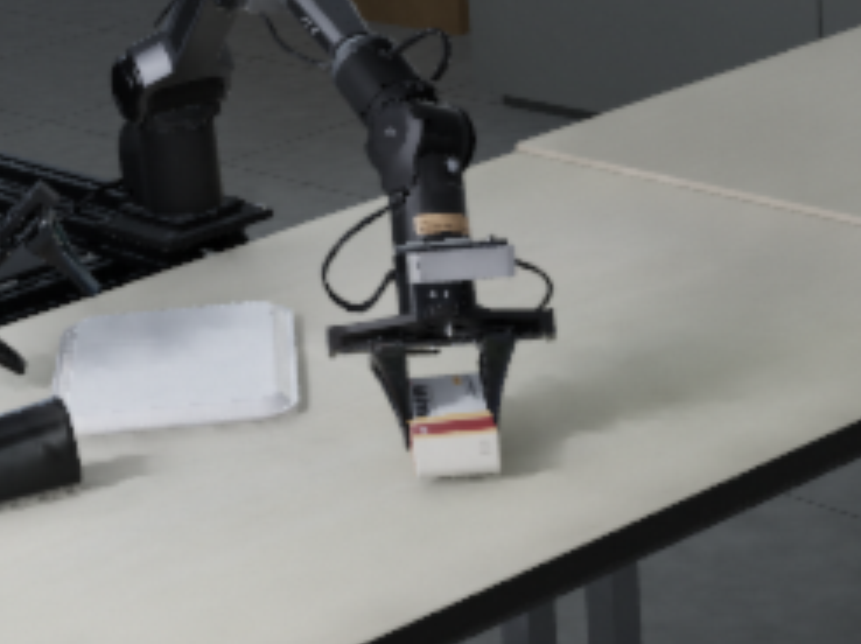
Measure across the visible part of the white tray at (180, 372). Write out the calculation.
Real size ≈ 19.8 cm
Edges: (52, 379), (297, 358)
Apparent size = √((297 − 52)² + (379 − 358)²) = 246 px
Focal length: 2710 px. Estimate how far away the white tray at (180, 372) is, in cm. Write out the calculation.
Distance from the camera = focal length × real size ÷ apparent size = 2710 × 19.8 ÷ 246 = 218.1 cm
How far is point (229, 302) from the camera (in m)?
2.351
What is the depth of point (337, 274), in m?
2.387
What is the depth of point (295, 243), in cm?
248.6
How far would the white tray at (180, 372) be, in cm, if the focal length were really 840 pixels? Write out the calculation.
Distance from the camera = focal length × real size ÷ apparent size = 840 × 19.8 ÷ 246 = 67.6 cm
